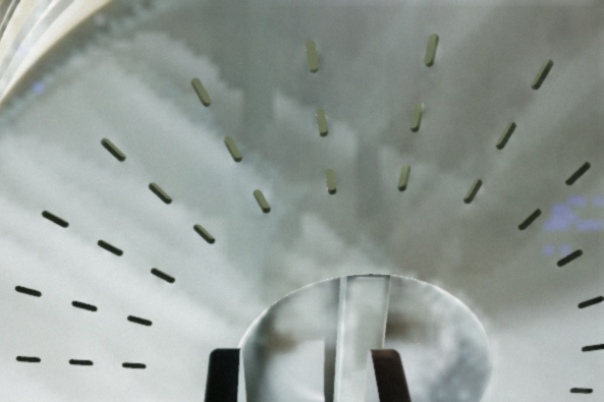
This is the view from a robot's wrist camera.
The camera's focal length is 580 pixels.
the point at 196,349 left or right of hand: left
Wrist camera up/down from the tool axis toward the point at 370,148: up
the point at 338,225 z distance from camera: 13 centimetres
claw alignment to the point at 338,225: right 1 centimetre, up 3 centimetres
left or right from the jaws to the point at 370,148: right
